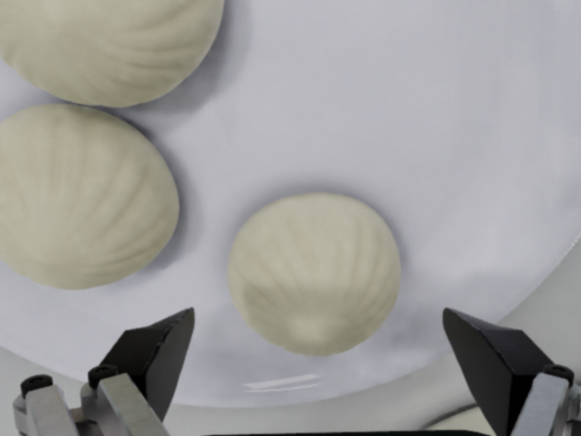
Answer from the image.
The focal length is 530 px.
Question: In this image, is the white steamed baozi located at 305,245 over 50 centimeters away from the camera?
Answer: No.

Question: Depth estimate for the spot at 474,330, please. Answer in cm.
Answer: Roughly 15.1 centimeters.

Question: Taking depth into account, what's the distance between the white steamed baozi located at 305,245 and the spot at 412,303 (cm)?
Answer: Roughly 8.3 centimeters.

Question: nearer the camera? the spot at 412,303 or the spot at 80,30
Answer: The spot at 80,30.

